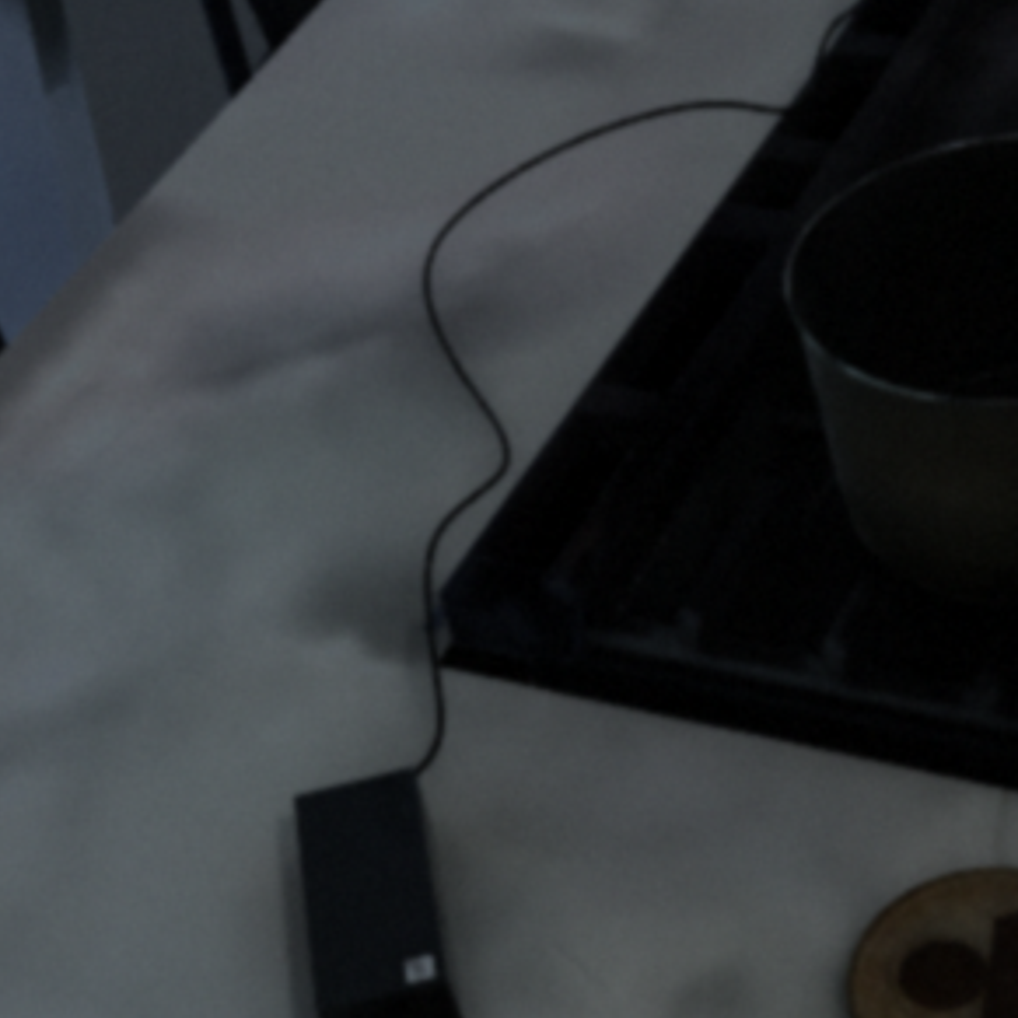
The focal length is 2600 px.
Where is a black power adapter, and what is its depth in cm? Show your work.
Pixel: (383, 932)
Edges: (308, 925), (443, 903)
Size in pixels = √((443 - 308)² + (925 - 903)²) = 137 px
Real size ≈ 5.0 cm
Distance = focal length × real size / size in pixels = 2600 × 5.0 / 137 = 94.9 cm
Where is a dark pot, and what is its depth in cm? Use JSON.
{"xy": [1002, 470], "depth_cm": 92.4}
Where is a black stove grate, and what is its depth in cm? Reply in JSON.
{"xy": [718, 585], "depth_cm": 102.6}
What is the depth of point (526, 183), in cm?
134.5
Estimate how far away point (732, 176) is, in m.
1.309
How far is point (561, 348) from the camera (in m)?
1.227
